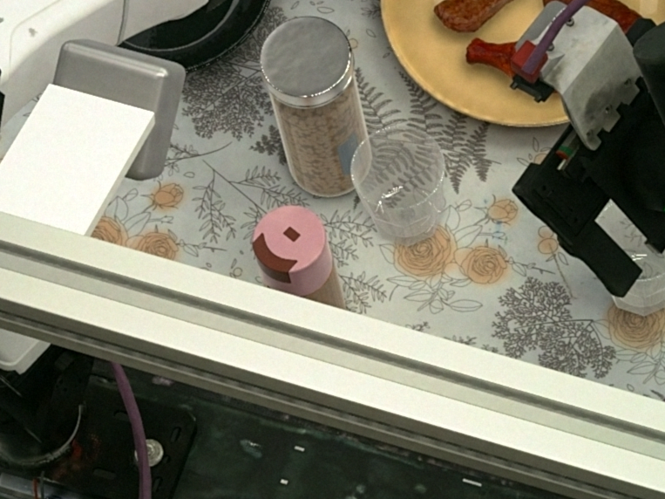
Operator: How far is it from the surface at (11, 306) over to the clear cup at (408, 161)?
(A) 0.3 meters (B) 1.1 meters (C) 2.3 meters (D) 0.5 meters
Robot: B
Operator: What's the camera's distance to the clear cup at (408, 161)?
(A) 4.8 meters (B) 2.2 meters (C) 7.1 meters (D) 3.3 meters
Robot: B
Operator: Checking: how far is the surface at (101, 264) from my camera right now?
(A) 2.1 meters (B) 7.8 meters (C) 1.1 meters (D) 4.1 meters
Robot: C
